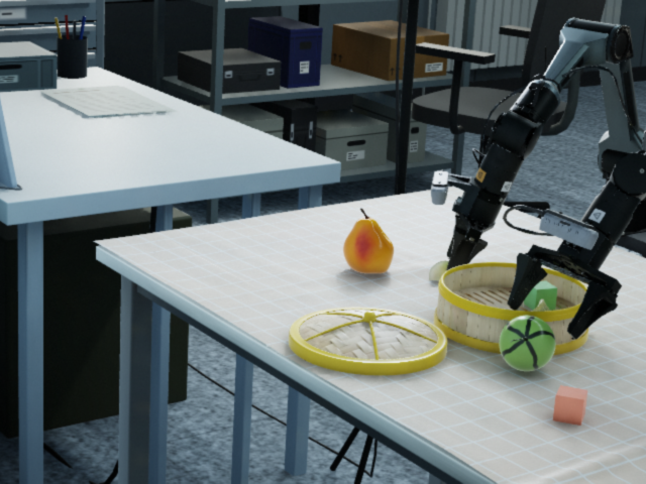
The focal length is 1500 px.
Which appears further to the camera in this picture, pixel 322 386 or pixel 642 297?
pixel 642 297

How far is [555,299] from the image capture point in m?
2.164

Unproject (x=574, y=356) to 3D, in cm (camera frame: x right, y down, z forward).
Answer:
(34.8, 15.8, 206.7)

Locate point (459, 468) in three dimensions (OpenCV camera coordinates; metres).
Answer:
(0.158, 0.262, 1.727)

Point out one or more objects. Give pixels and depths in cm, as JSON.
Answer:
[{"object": "yellow rimmed steamer lid", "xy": [348, 352], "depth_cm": 197.9}, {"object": "green striped watermelon ball", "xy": [518, 349], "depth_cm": 196.3}, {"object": "orange cube block", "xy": [569, 400], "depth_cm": 183.7}]

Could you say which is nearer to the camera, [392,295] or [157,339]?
[392,295]

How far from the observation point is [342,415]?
6.501 ft

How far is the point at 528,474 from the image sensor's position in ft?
5.577

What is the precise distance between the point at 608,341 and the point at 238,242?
66.6cm

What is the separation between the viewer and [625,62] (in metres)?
2.457

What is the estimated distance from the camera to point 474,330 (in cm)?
206.8

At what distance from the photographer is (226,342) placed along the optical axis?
7.238ft

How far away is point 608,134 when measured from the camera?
2575mm

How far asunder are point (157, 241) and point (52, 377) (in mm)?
1106

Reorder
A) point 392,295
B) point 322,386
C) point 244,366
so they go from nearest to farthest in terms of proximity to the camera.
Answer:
1. point 322,386
2. point 392,295
3. point 244,366

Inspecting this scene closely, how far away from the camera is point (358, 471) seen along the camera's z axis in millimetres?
3125

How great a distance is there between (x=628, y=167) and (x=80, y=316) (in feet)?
5.792

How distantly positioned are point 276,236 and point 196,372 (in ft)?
4.686
